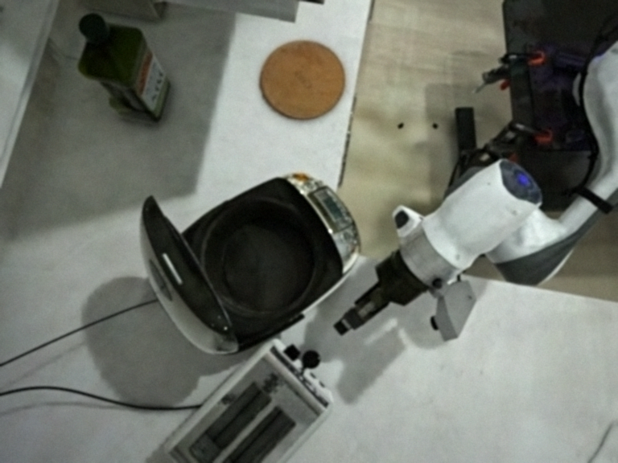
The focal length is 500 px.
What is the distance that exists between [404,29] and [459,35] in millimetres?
236

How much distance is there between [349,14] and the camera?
1.12 metres

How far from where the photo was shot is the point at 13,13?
18.83 inches

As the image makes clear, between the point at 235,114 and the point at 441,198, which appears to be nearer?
the point at 235,114

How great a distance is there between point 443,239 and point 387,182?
140.8cm

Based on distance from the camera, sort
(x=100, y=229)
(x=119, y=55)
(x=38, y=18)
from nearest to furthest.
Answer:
(x=38, y=18), (x=119, y=55), (x=100, y=229)

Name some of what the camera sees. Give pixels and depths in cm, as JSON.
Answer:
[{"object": "rice cooker", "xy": [164, 249], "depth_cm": 60.6}, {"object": "green oil bottle", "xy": [140, 99], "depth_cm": 95.1}, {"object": "brown round trivet", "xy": [285, 81], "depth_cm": 107.6}]

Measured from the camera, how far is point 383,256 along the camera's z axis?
1.96m

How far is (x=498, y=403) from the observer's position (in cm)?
95.6

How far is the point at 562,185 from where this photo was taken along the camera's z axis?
1236 millimetres

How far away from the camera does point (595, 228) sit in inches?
77.84

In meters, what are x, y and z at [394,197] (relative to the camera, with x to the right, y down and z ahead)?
(0.345, -0.138, 2.005)

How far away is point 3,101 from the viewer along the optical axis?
19.17 inches

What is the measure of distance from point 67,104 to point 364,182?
1205 mm

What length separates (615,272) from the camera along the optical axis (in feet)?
6.38

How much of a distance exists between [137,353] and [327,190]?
494 millimetres

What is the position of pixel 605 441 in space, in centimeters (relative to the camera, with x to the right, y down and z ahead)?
(56.1, 39.8, 94.2)
